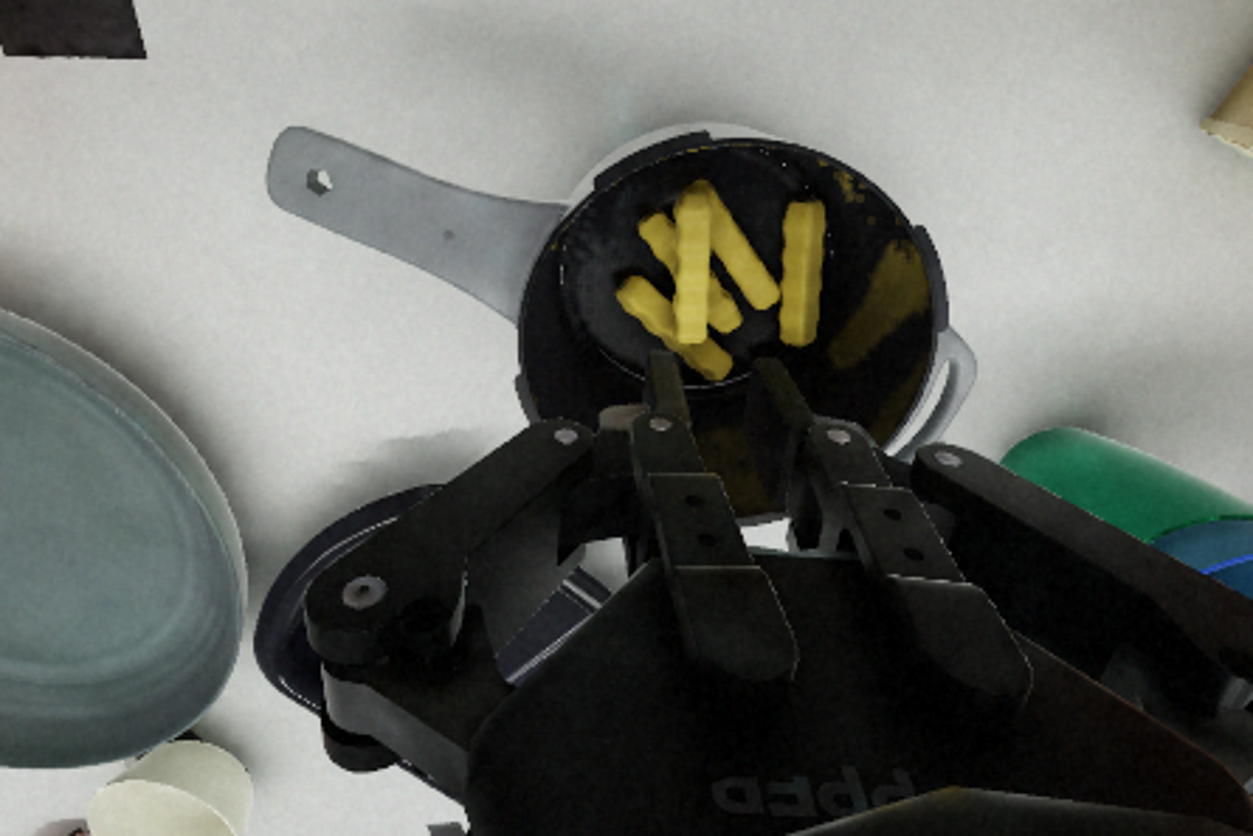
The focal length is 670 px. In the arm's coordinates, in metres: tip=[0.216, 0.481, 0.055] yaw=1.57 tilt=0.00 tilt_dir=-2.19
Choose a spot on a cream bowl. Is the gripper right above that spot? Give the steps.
Cream bowl: pixel (201, 792)
Where the gripper would land: (683, 308)
Offset right in the picture ≈ -0.212 m
Offset up in the picture ≈ -0.265 m
Picture right, in the arm's axes = (cos(yaw), sin(yaw)) = (cos(1.57), sin(1.57)) = (0.001, 1.000)
Picture up, in the arm's axes = (-sin(yaw), cos(yaw)) = (-1.000, 0.001)
Move = offset right × picture right + offset up × picture up = -0.212 × (0.001, 1.000) + (-0.265) × (-1.000, 0.001) = (0.265, -0.212) m
Target = tip + move = (0.216, 0.481) + (0.265, -0.212) = (0.481, 0.269) m
Distance to move = √(0.265² + (-0.212)²) = 0.339 m
Lined up (within 0.02 m)? 0.339 ≥ 0.02, so no
